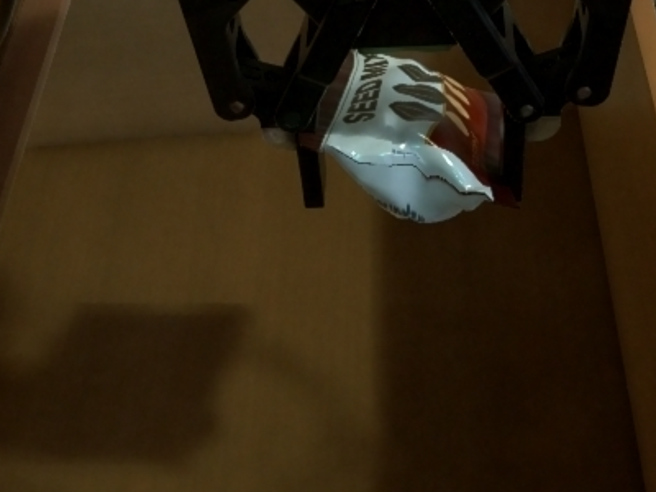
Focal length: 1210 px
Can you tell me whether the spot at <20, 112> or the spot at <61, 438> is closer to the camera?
The spot at <20, 112>

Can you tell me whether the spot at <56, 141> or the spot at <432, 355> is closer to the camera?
The spot at <432, 355>

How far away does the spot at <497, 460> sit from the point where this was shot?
Around 0.575m

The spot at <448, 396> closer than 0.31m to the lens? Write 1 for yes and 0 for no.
0

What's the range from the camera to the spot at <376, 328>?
Around 0.642m

